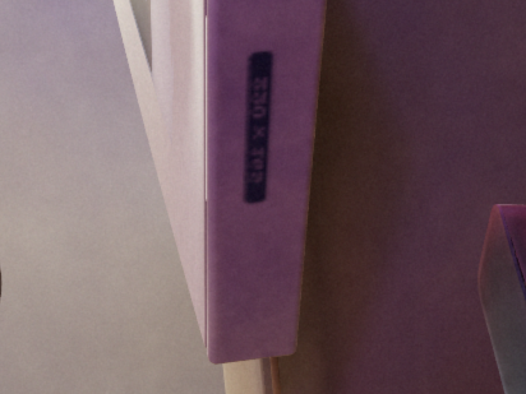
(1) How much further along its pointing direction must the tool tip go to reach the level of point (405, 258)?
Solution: About 85 mm.
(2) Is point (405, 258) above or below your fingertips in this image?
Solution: In the image, point (405, 258) is below the fingertips.
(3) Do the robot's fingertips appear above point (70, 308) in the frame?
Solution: Yes.
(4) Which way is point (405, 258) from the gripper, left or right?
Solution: Point (405, 258)? right.
